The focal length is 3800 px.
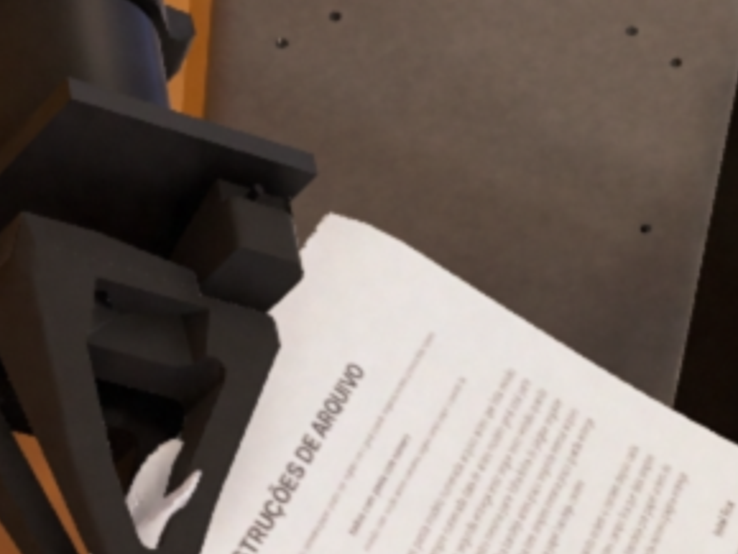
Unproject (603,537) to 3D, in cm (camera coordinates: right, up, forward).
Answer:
(5.5, -6.1, 88.9)

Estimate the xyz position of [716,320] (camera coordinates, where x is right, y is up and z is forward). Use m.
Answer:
(0.198, -0.025, 2.165)

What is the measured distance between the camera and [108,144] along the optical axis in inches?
32.52

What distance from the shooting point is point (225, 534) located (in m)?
0.82

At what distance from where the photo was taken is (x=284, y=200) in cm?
85.2

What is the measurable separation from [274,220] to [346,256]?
3.55 inches

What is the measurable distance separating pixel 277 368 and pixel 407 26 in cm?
43.4

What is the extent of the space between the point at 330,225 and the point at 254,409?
0.376ft

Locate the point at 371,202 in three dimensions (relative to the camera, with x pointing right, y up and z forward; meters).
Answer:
(0.001, 0.026, 1.347)

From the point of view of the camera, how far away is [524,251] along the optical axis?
4.481ft

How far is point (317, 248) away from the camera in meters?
0.93

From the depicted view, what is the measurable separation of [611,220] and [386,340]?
0.46m

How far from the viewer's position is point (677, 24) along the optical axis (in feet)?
4.26

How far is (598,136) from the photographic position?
133.1 centimetres

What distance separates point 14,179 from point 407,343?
0.12 meters

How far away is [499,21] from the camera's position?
1.29 m

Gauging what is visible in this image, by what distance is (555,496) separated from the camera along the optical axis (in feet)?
2.93
